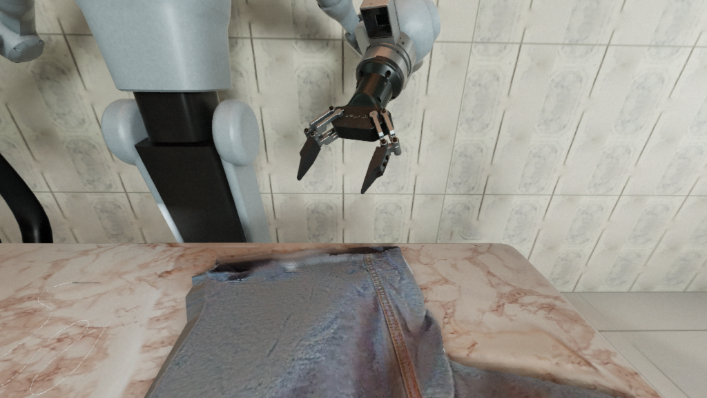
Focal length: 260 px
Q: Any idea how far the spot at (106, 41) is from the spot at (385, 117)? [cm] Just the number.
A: 48.7
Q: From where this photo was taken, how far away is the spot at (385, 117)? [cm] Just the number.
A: 31.1
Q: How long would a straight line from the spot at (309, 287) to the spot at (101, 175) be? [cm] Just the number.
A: 122.8
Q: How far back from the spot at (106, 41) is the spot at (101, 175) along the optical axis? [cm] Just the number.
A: 61.6
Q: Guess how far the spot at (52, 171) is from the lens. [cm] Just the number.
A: 102.6
